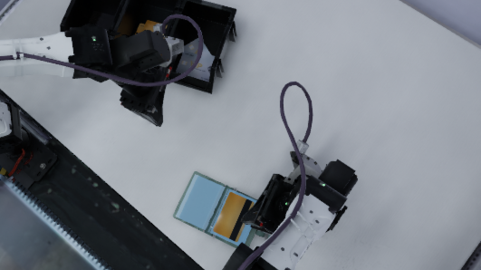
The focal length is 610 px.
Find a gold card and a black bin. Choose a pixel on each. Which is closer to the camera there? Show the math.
Gold card: pixel (231, 226), depth: about 120.9 cm
Black bin: pixel (216, 16), depth: about 134.9 cm
Depths: 120.9 < 134.9
Closer: gold card
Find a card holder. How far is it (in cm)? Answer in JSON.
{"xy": [204, 197], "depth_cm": 124.5}
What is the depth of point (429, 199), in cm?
118.7
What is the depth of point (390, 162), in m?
1.22
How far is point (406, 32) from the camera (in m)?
1.31
